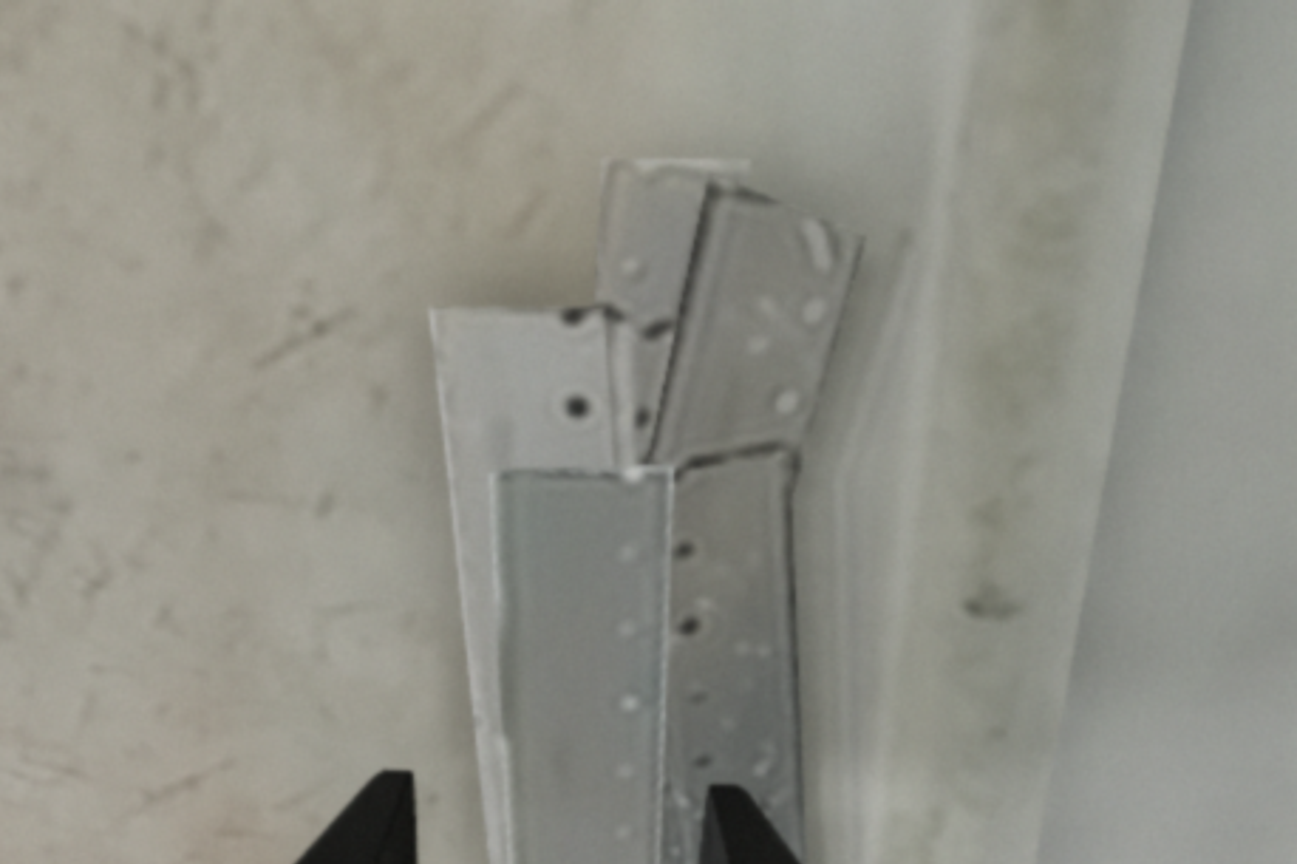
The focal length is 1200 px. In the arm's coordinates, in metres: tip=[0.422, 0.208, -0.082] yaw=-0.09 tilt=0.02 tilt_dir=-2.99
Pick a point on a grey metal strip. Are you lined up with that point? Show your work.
Grey metal strip: pixel (579, 525)
Spot straight below the gripper: (562, 787)
Error right in the image: about 0.000 m
Error up in the image: about 0.028 m
Image right, in the arm's axes = (cos(yaw), sin(yaw)) = (cos(-0.09), sin(-0.09)) = (0.996, -0.090)
Image up, in the arm's axes = (-sin(yaw), cos(yaw)) = (0.090, 0.996)
Move = error right * image right + error up * image up = 0.000 * (0.996, -0.090) + 0.028 * (0.090, 0.996) = (0.003, 0.028) m
Goal = tip + move = (0.422, 0.208) + (0.003, 0.028) = (0.425, 0.236) m
Length of the move = sqrt(0.003^2 + 0.028^2) = 0.028 m
Lined up (within 0.02 m)? 0.028 >= 0.02, so no
